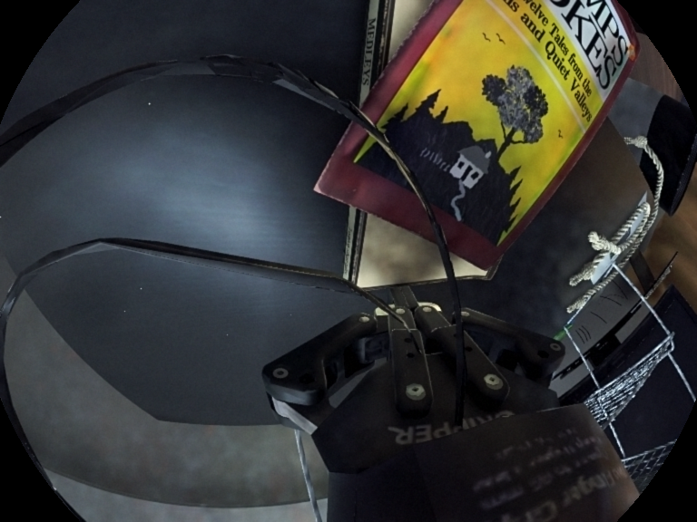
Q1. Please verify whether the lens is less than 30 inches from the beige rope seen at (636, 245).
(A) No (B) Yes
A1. (B) Yes

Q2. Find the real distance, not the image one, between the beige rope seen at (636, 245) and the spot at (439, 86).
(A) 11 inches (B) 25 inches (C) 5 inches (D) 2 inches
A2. (B) 25 inches

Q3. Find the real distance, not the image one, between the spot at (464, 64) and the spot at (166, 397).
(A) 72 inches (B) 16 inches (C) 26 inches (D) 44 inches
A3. (B) 16 inches

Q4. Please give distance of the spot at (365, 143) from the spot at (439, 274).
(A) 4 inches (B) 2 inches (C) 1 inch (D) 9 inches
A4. (A) 4 inches

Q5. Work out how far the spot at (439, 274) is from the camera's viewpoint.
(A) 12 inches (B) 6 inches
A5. (B) 6 inches

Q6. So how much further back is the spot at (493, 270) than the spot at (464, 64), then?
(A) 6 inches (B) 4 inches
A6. (B) 4 inches

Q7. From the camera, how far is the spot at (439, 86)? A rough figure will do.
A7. 3 inches.

